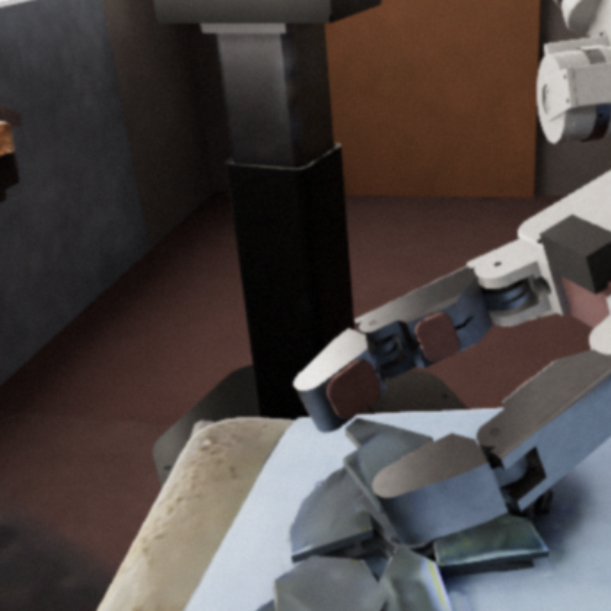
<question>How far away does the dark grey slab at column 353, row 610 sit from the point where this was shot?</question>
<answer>39.7 cm</answer>
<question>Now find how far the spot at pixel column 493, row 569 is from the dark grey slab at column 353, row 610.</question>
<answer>7.3 cm</answer>
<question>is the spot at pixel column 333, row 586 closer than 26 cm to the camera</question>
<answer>no</answer>
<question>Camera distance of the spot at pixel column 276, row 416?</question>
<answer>150.1 cm</answer>
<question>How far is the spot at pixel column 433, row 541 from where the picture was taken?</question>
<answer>42.7 cm</answer>
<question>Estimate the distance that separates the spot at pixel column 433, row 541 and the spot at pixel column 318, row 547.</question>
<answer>5.9 cm</answer>
